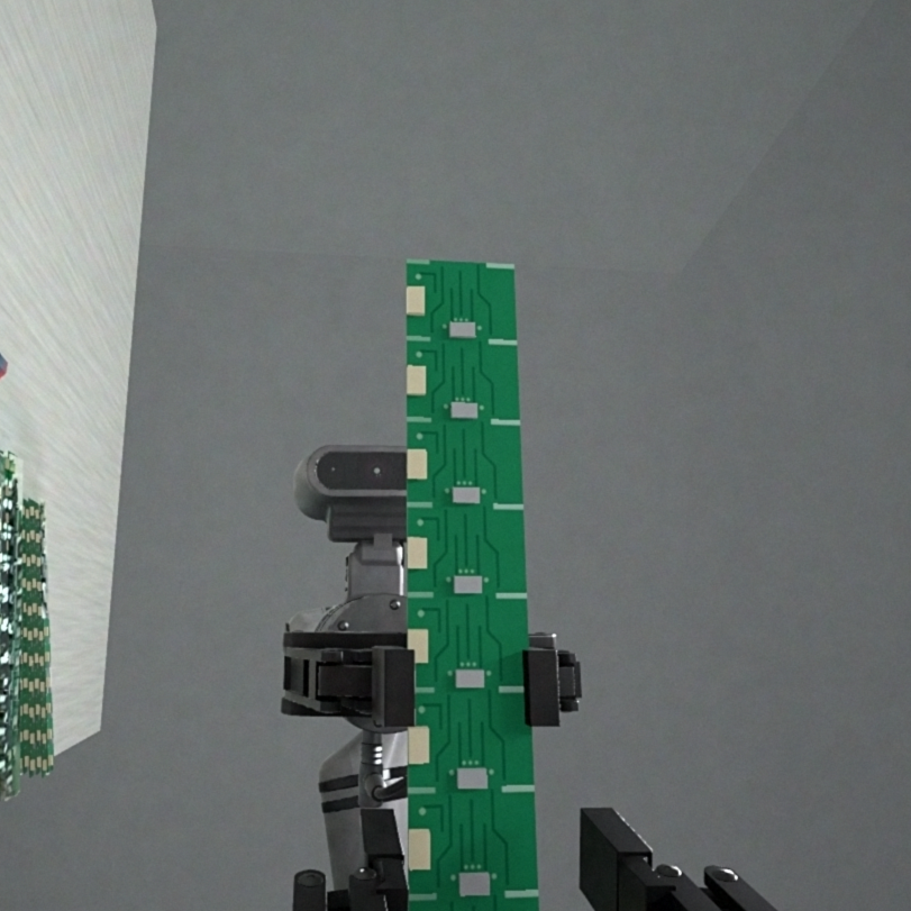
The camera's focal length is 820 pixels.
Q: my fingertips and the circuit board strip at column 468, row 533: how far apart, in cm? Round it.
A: 7 cm
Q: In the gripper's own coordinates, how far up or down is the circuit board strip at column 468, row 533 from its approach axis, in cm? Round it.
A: up by 7 cm
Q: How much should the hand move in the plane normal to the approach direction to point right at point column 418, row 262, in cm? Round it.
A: left by 1 cm, up by 14 cm
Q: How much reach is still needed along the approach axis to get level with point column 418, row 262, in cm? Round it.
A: 5 cm
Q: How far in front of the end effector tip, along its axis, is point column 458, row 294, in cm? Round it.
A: 4 cm
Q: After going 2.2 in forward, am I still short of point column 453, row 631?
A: no
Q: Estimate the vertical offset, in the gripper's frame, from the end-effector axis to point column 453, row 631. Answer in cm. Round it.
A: up by 4 cm
